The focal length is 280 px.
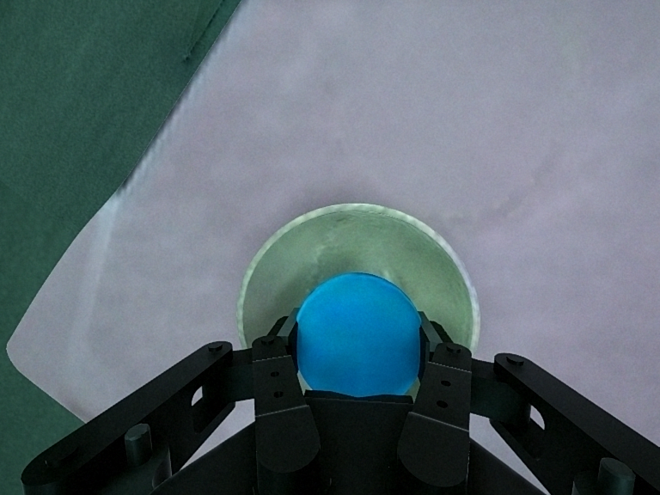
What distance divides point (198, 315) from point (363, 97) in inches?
7.35

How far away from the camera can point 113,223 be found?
0.650ft

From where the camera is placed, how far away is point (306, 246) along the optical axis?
163 millimetres

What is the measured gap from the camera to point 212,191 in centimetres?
18.8

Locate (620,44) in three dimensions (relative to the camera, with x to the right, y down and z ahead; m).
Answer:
(0.160, -0.112, 0.154)

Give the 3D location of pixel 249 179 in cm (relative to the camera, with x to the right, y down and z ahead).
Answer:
(-5.3, -4.5, 18.4)

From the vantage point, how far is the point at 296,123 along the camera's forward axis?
17.6cm

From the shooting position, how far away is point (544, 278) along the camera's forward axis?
177 millimetres

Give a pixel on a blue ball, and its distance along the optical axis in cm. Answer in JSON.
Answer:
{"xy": [355, 333], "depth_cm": 11.0}

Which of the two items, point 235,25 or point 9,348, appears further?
point 9,348

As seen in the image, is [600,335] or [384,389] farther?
[600,335]

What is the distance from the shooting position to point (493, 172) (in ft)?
0.557

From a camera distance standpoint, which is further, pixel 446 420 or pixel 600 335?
pixel 600 335

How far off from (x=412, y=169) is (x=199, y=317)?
0.180m

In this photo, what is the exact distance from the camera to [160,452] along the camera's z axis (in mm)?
68

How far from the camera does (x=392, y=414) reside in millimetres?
72

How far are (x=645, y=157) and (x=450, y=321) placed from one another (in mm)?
150

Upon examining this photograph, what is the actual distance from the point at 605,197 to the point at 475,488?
0.635 feet
